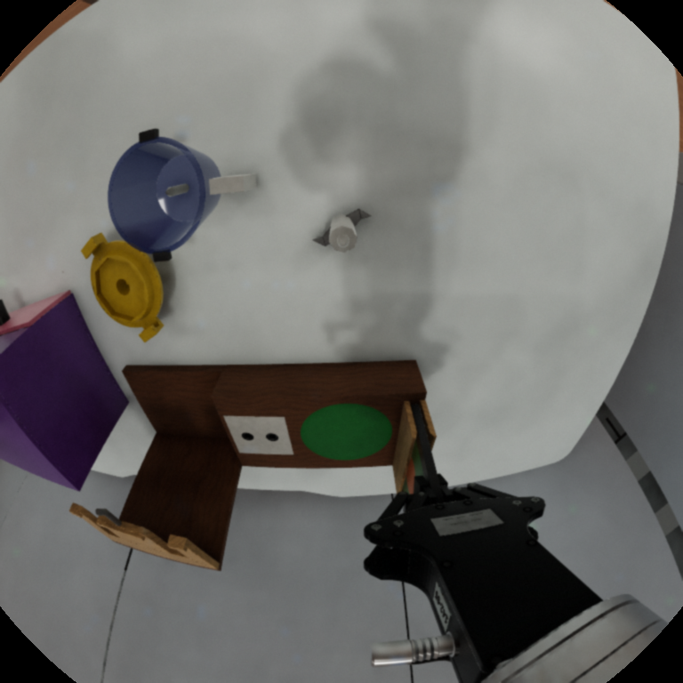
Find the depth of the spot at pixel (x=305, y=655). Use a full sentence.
From the look of it, the spot at pixel (x=305, y=655) is 198 millimeters from the camera.
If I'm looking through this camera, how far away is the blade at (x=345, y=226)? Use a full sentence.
In this image, the depth of the blade at (x=345, y=226) is roughly 148 millimeters.
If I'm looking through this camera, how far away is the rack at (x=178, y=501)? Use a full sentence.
Relative to the camera, the rack at (x=178, y=501) sits at a depth of 221 millimeters.
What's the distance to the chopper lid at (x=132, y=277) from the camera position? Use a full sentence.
Seen from the camera, the chopper lid at (x=132, y=277) lies at a depth of 169 millimeters.
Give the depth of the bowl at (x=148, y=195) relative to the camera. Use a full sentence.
Measured from the camera, the bowl at (x=148, y=195) is 152 millimeters away.
